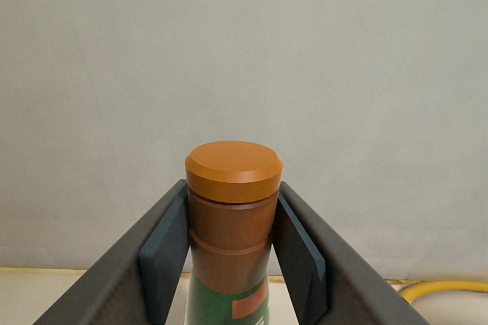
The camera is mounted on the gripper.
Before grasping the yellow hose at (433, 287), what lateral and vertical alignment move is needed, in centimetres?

right: 32.5; down: 22.2

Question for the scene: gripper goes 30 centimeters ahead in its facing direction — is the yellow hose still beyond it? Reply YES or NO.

NO

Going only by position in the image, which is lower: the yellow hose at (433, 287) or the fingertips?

the yellow hose at (433, 287)

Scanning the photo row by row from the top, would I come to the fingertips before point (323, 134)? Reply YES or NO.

NO

